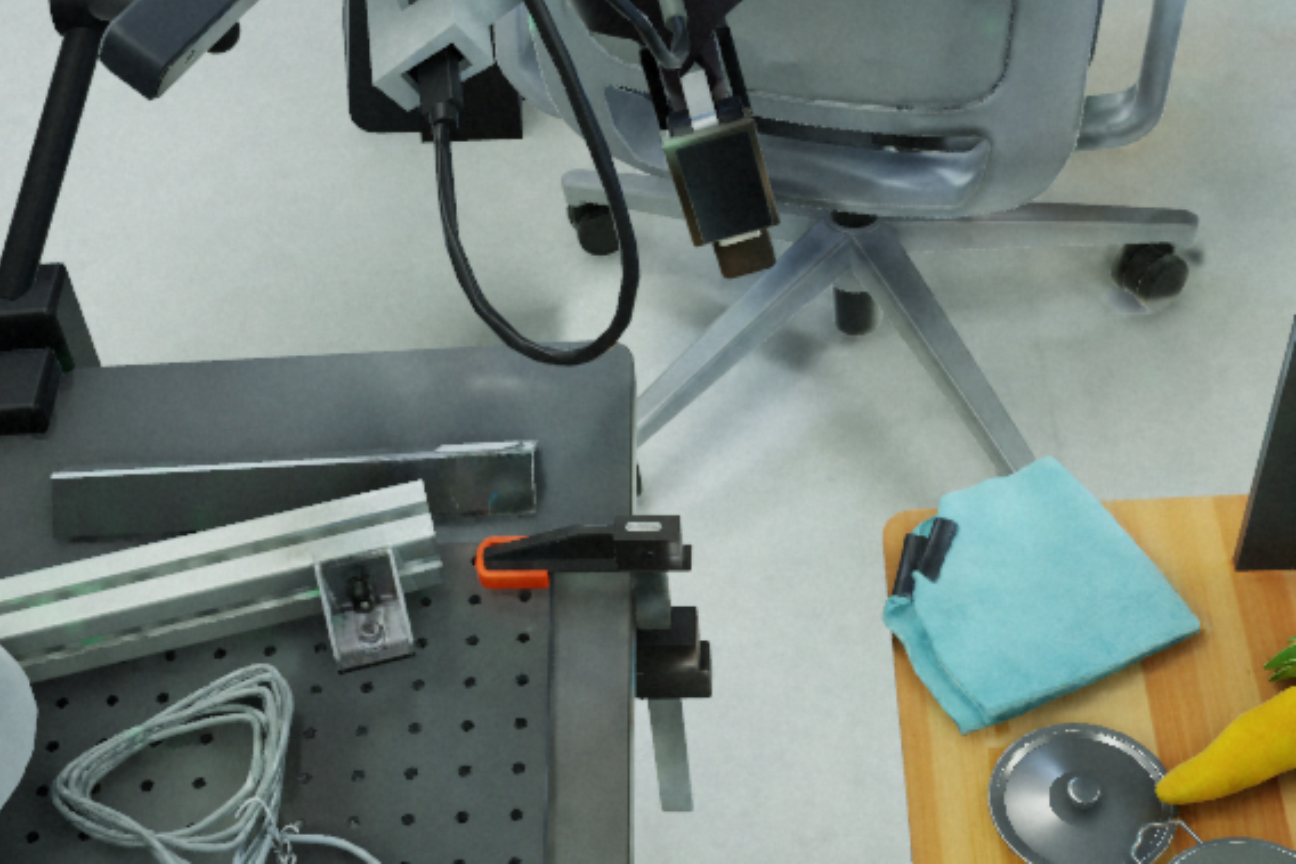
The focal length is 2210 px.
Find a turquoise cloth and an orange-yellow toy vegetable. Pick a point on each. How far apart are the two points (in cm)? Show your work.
Turquoise cloth: at (1023, 630), depth ≈ 124.5 cm
Orange-yellow toy vegetable: at (1219, 762), depth ≈ 115.5 cm
Offset across the image ≈ 10.1 cm
Depth offset = 124.5 - 115.5 = 9.0 cm
Distance = sqrt(offset across the image^2 + depth offset^2) = sqrt(10.1^2 + 9.0^2) = 13.5 cm
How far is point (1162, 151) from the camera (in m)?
2.405
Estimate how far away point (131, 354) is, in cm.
234.7
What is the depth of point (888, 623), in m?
1.256
